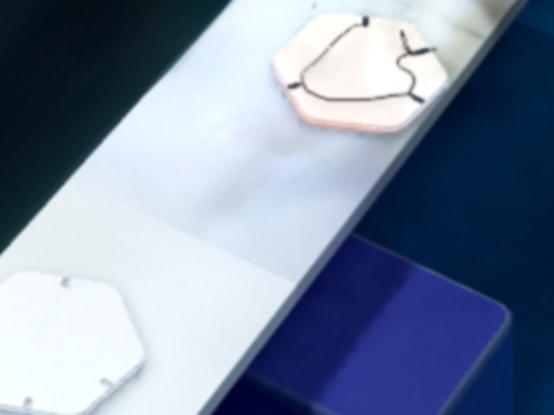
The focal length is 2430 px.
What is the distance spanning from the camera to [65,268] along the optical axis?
301.3 cm

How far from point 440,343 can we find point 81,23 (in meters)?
0.66

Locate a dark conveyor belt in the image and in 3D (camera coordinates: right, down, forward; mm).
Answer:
(119, 11), at (-217, -272, 3347)

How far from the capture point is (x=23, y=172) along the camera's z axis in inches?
123.09

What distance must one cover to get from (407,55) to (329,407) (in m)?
0.51

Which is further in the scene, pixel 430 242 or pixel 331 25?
pixel 430 242

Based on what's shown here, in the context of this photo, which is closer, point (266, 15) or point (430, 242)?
point (266, 15)

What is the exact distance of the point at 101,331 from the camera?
2.93 m

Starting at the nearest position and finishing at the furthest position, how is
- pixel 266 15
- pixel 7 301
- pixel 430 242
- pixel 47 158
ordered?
pixel 7 301 < pixel 47 158 < pixel 266 15 < pixel 430 242

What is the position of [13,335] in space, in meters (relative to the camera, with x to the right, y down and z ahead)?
(-0.318, 0.154, 2.918)

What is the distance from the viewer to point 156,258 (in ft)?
9.95

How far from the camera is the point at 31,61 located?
3.27 meters

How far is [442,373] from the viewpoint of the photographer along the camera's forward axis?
124.82 inches

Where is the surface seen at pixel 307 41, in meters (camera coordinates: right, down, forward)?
(0.041, -0.226, 3.300)

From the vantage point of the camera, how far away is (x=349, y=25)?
10.911 ft

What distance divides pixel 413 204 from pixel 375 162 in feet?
3.13

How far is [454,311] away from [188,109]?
0.45 meters

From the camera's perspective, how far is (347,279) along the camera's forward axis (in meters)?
3.28
